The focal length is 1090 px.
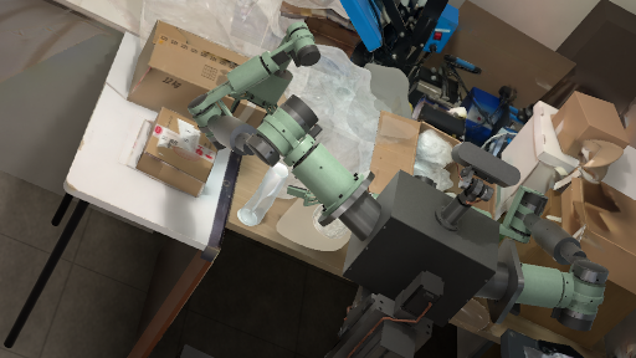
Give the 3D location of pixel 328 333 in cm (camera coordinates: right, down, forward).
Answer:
(3.9, 57.4, 406.2)

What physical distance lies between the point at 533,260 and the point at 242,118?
931mm

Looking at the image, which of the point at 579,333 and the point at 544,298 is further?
the point at 579,333

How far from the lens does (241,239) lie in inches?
164.03

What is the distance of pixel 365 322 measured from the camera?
7.855ft

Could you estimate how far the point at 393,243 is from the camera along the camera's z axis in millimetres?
2401

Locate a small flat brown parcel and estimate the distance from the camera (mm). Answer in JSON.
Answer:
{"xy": [170, 163], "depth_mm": 2914}

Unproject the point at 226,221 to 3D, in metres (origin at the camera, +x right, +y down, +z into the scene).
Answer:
(-0.250, 0.118, 3.003)

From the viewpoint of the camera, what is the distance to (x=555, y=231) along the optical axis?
2.736 metres

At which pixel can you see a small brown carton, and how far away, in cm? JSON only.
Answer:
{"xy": [580, 123], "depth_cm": 322.0}

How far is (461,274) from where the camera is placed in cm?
242.4

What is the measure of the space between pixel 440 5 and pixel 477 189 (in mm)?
1204

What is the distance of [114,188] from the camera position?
2856 millimetres

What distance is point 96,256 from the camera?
377.6 centimetres

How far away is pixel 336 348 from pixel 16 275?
1.485 m

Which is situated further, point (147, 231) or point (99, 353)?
point (147, 231)

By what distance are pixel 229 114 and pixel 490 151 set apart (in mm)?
1237

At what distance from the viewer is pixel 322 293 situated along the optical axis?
4.182m

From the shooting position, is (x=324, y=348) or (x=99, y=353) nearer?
(x=99, y=353)
